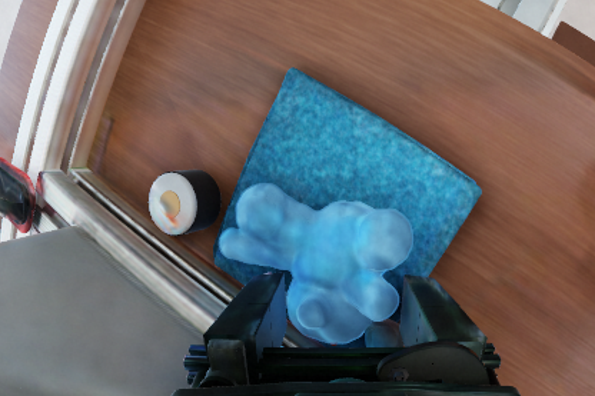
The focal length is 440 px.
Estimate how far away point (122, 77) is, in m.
0.230
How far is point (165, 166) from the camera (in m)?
0.231
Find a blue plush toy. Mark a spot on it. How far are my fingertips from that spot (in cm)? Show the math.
Where the fingertips would meet: pixel (343, 297), depth ≈ 17.3 cm
Blue plush toy: pixel (349, 259), depth ≈ 16.9 cm
Forward = object depth − fingertip depth = 16.9 − 17.3 = -0.4 cm
Right of the fingertips ≈ 0.2 cm
Down from the fingertips ≈ -1.5 cm
Straight-line distance = √(forward² + right² + down²) = √((-0.4)² + 0.2² + (-1.5)²) = 1.6 cm
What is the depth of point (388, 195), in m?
0.184
